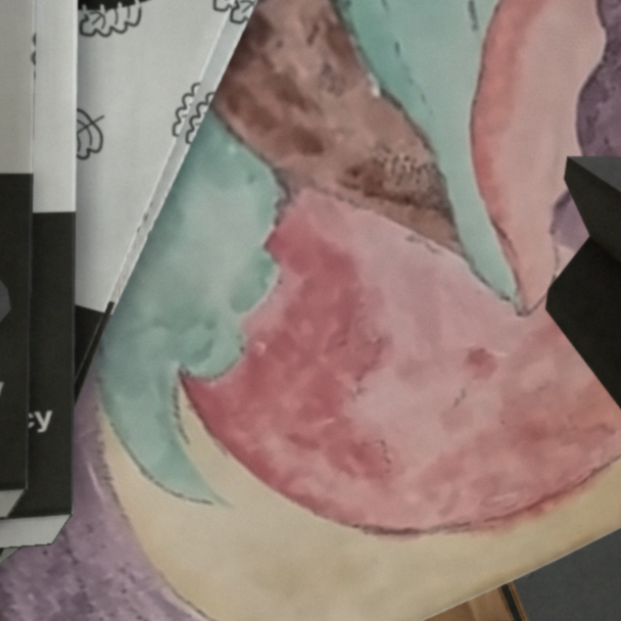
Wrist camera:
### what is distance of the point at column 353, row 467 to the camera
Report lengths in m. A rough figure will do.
It's roughly 0.24 m from the lens.

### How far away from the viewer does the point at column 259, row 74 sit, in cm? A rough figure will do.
Estimated at 20 cm.

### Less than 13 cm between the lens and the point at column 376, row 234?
No.

